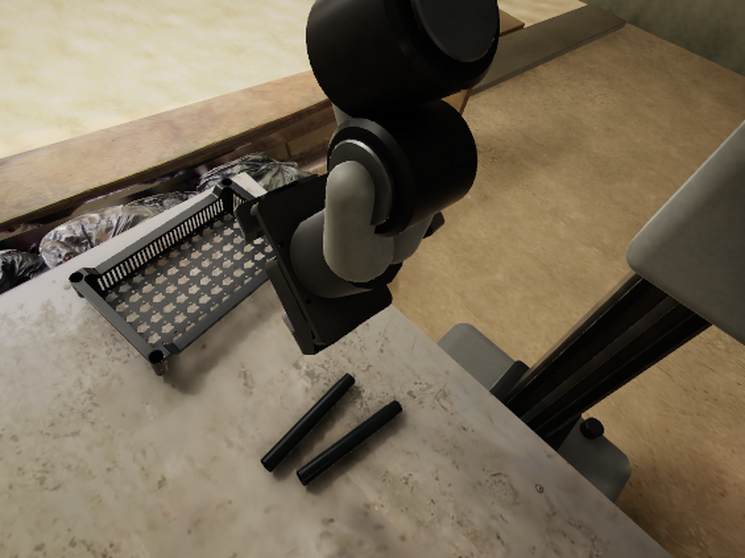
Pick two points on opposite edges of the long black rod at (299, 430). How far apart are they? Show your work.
Actual size ≈ 13.7 cm
Edge pixels: (265, 467), (352, 377)
Size in the image = √((352 − 265)² + (467 − 377)²) = 125 px
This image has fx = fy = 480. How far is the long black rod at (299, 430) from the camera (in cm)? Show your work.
Depth = focal length × actual size ÷ size in the image = 480 × 13.7 ÷ 125 = 52.6 cm
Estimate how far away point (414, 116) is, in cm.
21.3
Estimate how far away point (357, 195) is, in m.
0.209
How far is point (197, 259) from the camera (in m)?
0.663
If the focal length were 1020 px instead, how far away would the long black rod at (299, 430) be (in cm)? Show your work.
Depth = focal length × actual size ÷ size in the image = 1020 × 13.7 ÷ 125 = 111.8 cm
